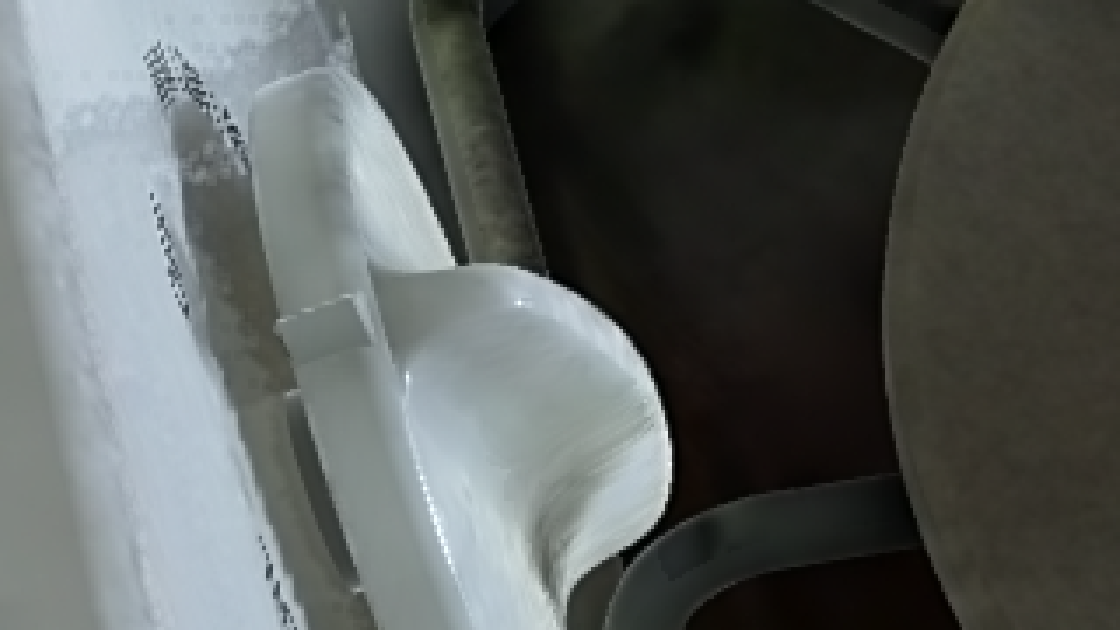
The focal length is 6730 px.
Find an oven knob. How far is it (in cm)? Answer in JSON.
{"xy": [484, 526], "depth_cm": 44.5}
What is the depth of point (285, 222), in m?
0.441
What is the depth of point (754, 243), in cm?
74.7
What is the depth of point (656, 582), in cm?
67.3
